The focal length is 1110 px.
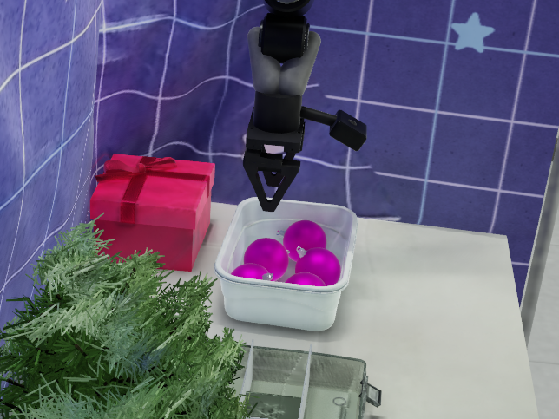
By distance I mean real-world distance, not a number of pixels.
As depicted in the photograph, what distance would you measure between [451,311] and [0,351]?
780 millimetres

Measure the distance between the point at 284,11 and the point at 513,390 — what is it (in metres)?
0.507

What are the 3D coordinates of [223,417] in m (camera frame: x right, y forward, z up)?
(-0.037, 0.725, -0.137)

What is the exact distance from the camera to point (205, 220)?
1.535 m

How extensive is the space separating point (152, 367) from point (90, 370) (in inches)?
2.08

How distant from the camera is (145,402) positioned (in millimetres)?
646

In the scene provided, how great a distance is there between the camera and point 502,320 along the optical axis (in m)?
1.409

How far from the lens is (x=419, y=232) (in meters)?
1.602

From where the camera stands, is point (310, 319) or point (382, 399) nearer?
point (382, 399)

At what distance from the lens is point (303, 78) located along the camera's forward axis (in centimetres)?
131.4

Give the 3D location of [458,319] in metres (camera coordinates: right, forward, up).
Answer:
(0.225, 1.403, -0.139)

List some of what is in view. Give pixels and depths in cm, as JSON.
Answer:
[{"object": "red gift box", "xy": [168, 199], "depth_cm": 143.7}]

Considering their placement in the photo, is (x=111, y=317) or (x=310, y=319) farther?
(x=310, y=319)

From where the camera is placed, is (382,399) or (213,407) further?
(382,399)

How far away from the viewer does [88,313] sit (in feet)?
2.152

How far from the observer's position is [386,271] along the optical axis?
1496 mm

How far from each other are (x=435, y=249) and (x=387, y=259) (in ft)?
0.261

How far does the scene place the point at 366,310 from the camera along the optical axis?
4.618 ft
